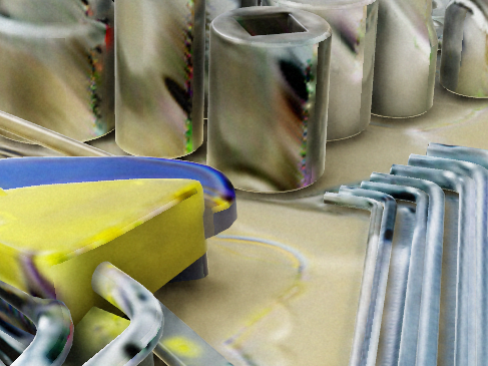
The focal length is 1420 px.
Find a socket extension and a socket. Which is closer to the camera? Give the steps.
Socket extension: at (475, 19), depth: about 38.5 cm
Socket: at (254, 131), depth: about 32.8 cm
Comparison: 32.8 < 38.5
Closer: socket
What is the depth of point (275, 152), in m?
0.330
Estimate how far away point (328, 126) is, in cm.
36.2
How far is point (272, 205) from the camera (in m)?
0.332
